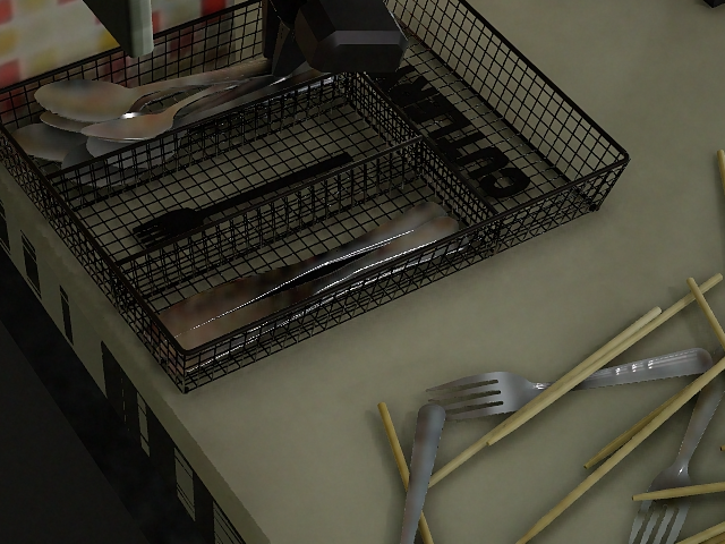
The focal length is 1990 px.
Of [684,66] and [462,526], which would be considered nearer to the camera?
[462,526]

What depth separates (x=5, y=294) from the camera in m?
1.436

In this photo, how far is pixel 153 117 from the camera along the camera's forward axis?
127.6 cm

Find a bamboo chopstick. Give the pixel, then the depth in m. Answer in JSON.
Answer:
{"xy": [651, 325], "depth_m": 1.191}

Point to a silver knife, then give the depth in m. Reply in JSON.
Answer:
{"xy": [211, 304], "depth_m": 1.194}

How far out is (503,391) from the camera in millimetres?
1148

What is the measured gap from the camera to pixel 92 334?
3.927 feet

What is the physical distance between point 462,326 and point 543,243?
3.54 inches

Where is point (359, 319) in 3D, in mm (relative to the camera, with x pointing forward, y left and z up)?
(1199, 2, -28)

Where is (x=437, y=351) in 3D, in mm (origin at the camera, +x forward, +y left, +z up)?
(1182, -45, -47)

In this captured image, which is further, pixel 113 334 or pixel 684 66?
pixel 684 66

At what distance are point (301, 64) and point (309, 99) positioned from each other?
2.3 centimetres

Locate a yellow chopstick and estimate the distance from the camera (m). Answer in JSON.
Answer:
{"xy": [390, 425], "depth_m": 1.127}

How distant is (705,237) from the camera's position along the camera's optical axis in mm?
1255

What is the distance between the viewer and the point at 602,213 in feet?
4.161

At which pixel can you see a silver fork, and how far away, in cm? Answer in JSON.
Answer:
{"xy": [511, 384], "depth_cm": 115.2}

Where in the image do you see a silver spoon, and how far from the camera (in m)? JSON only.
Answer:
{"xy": [65, 103], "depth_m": 1.272}

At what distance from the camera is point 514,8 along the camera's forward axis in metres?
1.412

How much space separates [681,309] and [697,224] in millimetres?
76

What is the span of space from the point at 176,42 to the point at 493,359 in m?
0.322

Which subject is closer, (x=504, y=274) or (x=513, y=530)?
(x=513, y=530)

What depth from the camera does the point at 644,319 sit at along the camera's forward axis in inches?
46.83
